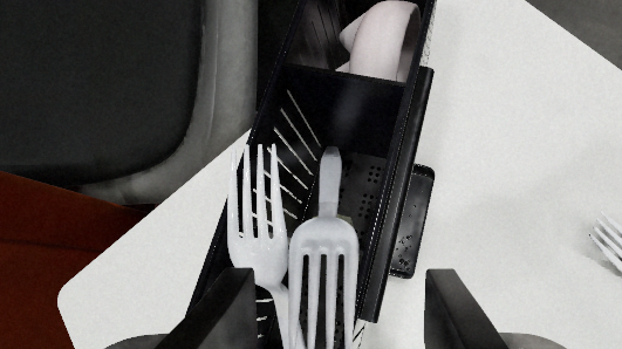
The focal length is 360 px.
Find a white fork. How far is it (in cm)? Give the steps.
Pixel: (325, 228)
Opposite edges: (289, 253), (358, 253)
Span in pixels = 358 - 289 = 69 px
Physical span ~ 2.5 cm
Distance = focal length * physical span / span in pixels = 360 * 2.5 / 69 = 13.0 cm
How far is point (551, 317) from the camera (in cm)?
22.5
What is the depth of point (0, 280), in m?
0.391
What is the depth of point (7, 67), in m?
0.621
